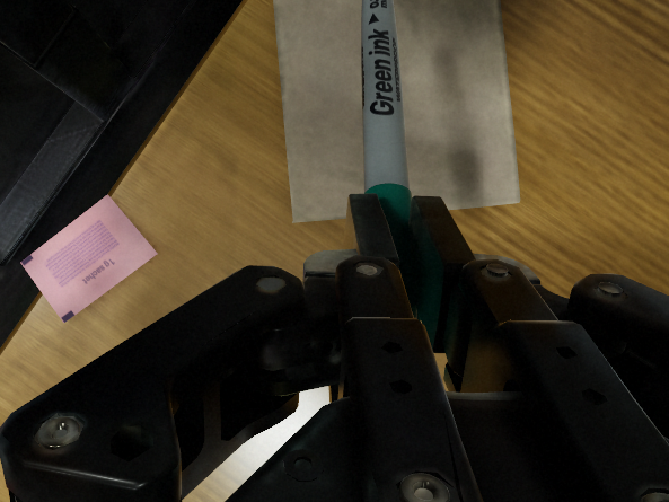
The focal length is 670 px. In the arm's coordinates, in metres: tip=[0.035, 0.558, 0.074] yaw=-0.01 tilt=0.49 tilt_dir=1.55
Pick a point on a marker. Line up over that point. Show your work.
Marker: pixel (392, 146)
Where the gripper would land: (384, 228)
Gap right in the picture ≈ 0.001 m
Gap up in the picture ≈ 0.022 m
Picture right, in the arm's axes = (cos(yaw), sin(yaw)) = (cos(-0.01), sin(-0.01)) = (1.000, -0.010)
Picture up, in the arm's axes = (-sin(yaw), cos(yaw)) = (0.010, 1.000)
Move = gap right · picture right + gap up · picture up = 0.001 · (1.000, -0.010) + 0.022 · (0.010, 1.000) = (0.001, 0.022) m
New position = tip + move = (0.035, 0.558) + (0.001, 0.022) = (0.036, 0.580) m
Distance to move = √(0.001² + 0.022²) = 0.022 m
Lined up before the move (within 0.02 m)? 0.022 ≥ 0.02, so no
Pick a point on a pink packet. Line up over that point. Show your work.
Pink packet: pixel (91, 239)
Where the gripper would land: (384, 228)
Gap right in the picture ≈ -0.112 m
Gap up in the picture ≈ -0.004 m
Picture right, in the arm's axes = (cos(yaw), sin(yaw)) = (cos(-0.01), sin(-0.01)) = (1.000, -0.010)
Picture up, in the arm's axes = (-sin(yaw), cos(yaw)) = (0.010, 1.000)
Move = gap right · picture right + gap up · picture up = -0.112 · (1.000, -0.010) + (-0.004) · (0.010, 1.000) = (-0.112, -0.003) m
New position = tip + move = (0.035, 0.558) + (-0.112, -0.003) = (-0.077, 0.555) m
Distance to move = √((-0.112)² + (-0.003)²) = 0.112 m
Lined up before the move (within 0.02 m)? 0.112 ≥ 0.02, so no
